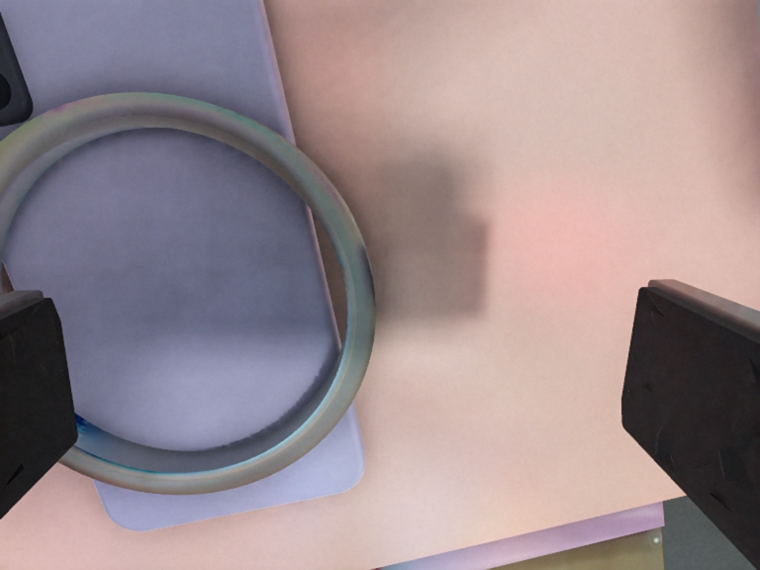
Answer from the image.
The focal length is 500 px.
What's the left/right, up/down, in/out move that gets the jaws onto the spot at pixel (x=240, y=187)?
[a] left by 3 cm, down by 2 cm, forward by 4 cm
[b] right by 3 cm, down by 2 cm, forward by 4 cm
[c] left by 3 cm, up by 2 cm, forward by 4 cm
[d] right by 3 cm, up by 2 cm, forward by 4 cm
c
Work out how much the end effector should move sideways and vertically to point at the spot at pixel (x=202, y=376).
[a] left by 4 cm, down by 2 cm
[b] left by 4 cm, up by 2 cm
[c] right by 4 cm, up by 2 cm
[d] right by 4 cm, down by 2 cm
a
which direction should the robot hand go, and how much, to face the spot at pixel (x=410, y=28) straight on
[a] right by 1 cm, down by 6 cm
[b] right by 1 cm, up by 6 cm
b
In the direction the fingers point, how far is the spot at pixel (x=202, y=376) ahead of the jaws?
[a] 4 cm
[b] 2 cm
[c] 9 cm
[d] 1 cm
a
